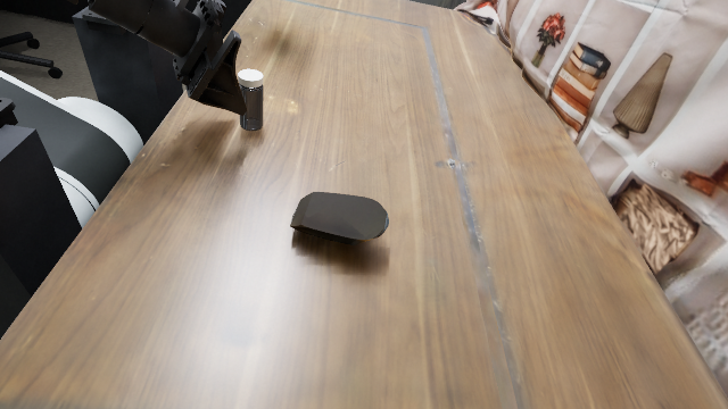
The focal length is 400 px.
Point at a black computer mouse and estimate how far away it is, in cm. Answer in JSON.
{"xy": [340, 215], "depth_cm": 47.5}
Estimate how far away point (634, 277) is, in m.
0.550
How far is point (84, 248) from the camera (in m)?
0.430
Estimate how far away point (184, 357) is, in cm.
36.9
